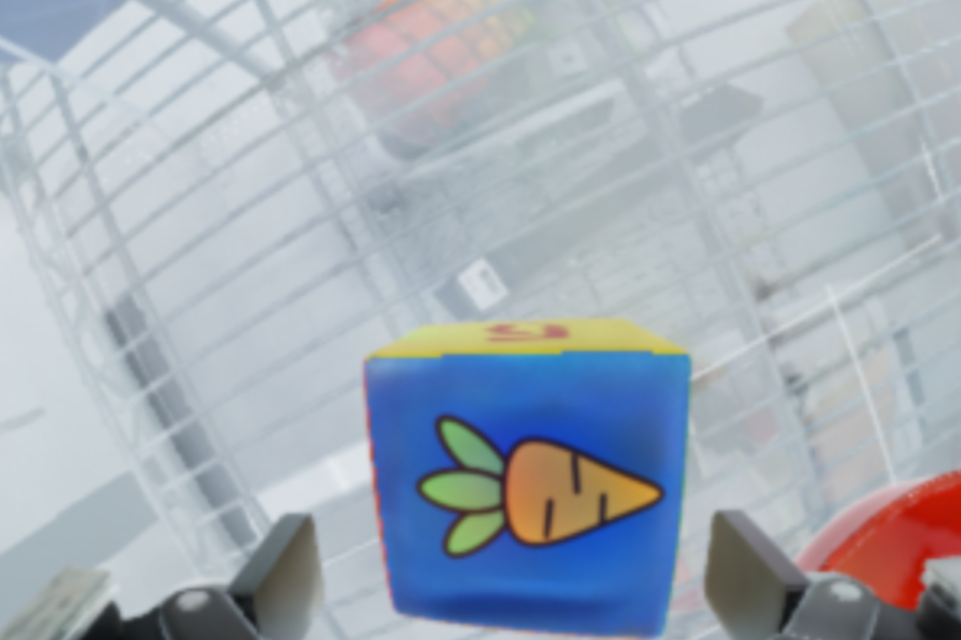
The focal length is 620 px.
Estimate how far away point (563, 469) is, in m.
0.143
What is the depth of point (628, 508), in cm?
14.5
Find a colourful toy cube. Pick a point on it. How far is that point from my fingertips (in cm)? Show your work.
Where the fingertips would meet: at (515, 533), depth ≈ 14.1 cm
Colourful toy cube: at (491, 534), depth ≈ 14.7 cm
Forward = object depth − fingertip depth = 14.7 − 14.1 = 0.6 cm
Right of the fingertips ≈ -0.6 cm
Down from the fingertips ≈ 0.2 cm
Distance = √(forward² + right² + down²) = √(0.6² + (-0.6)² + 0.2²) = 0.9 cm
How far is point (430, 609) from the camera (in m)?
0.158
